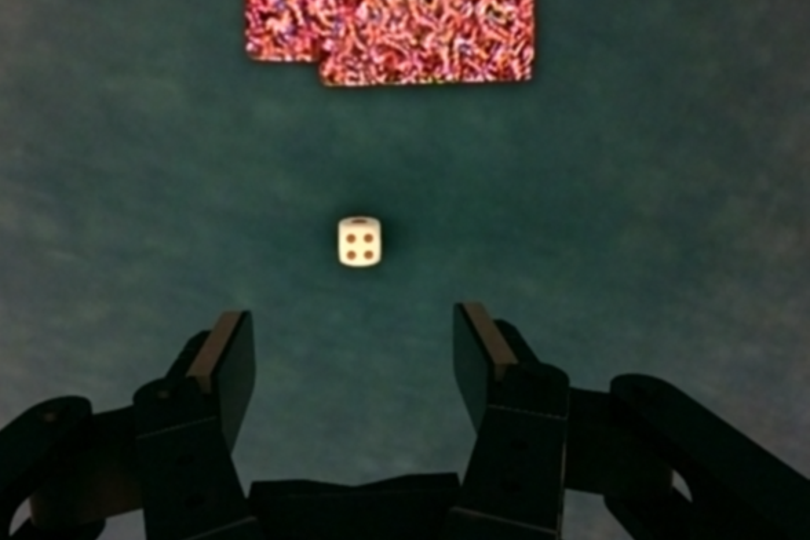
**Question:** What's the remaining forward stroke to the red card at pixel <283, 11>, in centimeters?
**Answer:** Close to 9.8 centimeters.

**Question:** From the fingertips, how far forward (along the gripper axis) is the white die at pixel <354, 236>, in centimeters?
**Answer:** Close to 8.4 centimeters.

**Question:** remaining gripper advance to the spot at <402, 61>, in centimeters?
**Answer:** 9.6 centimeters forward.

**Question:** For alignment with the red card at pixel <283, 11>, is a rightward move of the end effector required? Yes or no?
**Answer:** no

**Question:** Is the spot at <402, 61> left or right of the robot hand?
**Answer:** Easy: right.

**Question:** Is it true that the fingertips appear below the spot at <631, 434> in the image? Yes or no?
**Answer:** No.

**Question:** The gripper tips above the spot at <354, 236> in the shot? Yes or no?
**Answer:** No.

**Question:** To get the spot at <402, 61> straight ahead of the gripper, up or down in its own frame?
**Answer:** Move up.

